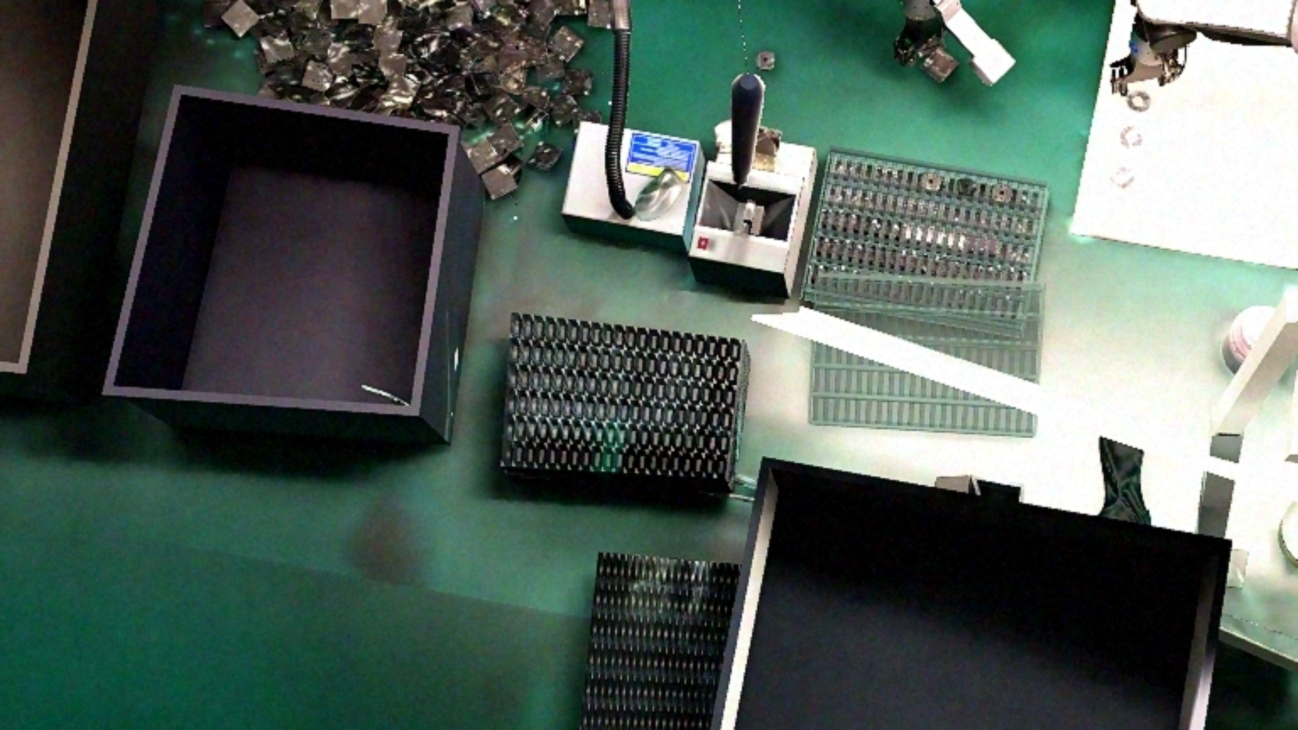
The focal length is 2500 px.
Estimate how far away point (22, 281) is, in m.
3.45
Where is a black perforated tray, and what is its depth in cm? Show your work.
Location: (656, 384)
Opposite edges: (505, 398), (745, 413)
Size in pixels = sqrt((745 - 505)^2 + (413 - 398)^2) = 240 px
Actual size: about 30.8 cm
Distance from the camera = focal length * actual size / size in pixels = 2500 * 30.8 / 240 = 320.8 cm
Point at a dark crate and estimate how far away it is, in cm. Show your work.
Location: (335, 333)
Opposite edges: (135, 249), (471, 298)
Size in pixels = sqrt((471 - 135)^2 + (298 - 249)^2) = 340 px
Actual size: about 44.1 cm
Distance from the camera = focal length * actual size / size in pixels = 2500 * 44.1 / 340 = 324.3 cm
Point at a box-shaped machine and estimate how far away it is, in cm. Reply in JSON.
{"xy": [742, 257], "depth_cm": 321.0}
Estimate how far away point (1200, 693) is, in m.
2.84
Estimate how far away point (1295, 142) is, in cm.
330.3
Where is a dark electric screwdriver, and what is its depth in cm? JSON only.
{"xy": [742, 149], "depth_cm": 310.1}
